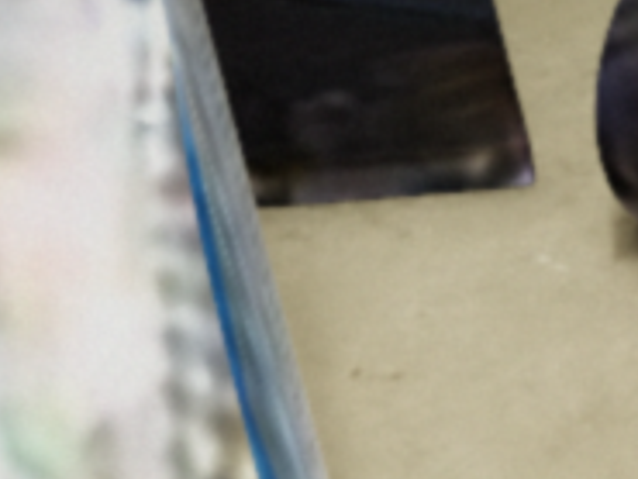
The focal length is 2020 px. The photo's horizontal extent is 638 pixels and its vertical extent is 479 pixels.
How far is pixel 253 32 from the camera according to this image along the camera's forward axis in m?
0.688

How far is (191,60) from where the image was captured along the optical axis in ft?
1.241

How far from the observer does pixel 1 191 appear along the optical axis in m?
0.357

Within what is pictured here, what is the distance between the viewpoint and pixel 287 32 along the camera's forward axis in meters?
0.682

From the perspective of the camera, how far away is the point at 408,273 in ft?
1.874

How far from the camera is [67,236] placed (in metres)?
0.364

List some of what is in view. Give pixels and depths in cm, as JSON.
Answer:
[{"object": "spray can", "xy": [163, 398], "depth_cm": 38.2}]

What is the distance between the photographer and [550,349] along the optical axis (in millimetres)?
527

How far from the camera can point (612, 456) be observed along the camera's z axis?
486 millimetres
